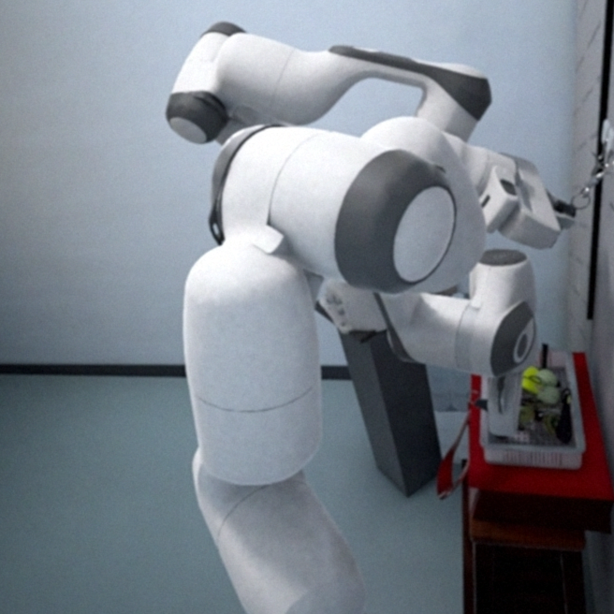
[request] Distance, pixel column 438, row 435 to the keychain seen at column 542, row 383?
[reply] about 59.7 cm
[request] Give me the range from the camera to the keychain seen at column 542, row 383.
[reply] about 100.9 cm
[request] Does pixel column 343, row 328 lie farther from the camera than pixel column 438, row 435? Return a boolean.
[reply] false
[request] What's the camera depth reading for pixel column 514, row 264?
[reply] about 74.1 cm
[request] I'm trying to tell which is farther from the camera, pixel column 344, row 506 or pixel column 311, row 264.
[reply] pixel column 344, row 506
